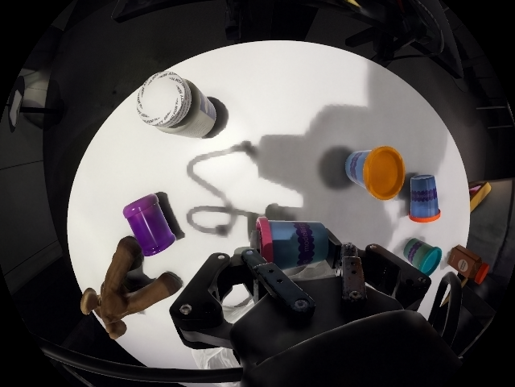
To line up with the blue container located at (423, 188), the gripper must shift right.
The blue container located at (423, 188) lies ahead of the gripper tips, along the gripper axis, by 0.2 inches.
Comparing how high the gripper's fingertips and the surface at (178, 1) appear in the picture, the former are lower.
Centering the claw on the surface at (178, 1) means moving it 5.1 inches left and 11.3 inches up.
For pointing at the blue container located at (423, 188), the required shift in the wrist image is up.
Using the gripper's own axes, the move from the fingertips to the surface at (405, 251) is 8.1 inches right, 2.4 inches down and 1.2 inches forward.
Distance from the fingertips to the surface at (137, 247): 7.9 inches.
